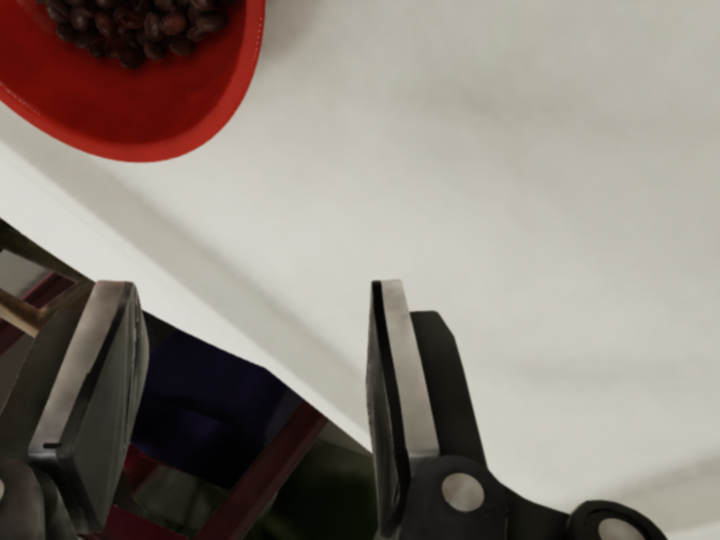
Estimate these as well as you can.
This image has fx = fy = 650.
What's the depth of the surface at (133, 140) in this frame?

The surface at (133, 140) lies at roughly 0.243 m from the camera.

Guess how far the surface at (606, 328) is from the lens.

In camera coordinates, the surface at (606, 328) has a depth of 0.278 m.

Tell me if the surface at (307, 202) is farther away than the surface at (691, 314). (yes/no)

yes

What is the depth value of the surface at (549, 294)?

The estimated depth of the surface at (549, 294) from the camera is 0.278 m.

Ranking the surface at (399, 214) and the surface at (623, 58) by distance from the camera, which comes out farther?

Of the surface at (399, 214) and the surface at (623, 58), the more distant from the viewpoint is the surface at (399, 214).

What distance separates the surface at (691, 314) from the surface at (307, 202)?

The 3D distance between the surface at (691, 314) and the surface at (307, 202) comes to 0.165 m.

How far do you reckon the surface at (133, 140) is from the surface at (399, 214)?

The surface at (133, 140) and the surface at (399, 214) are 0.114 m apart.

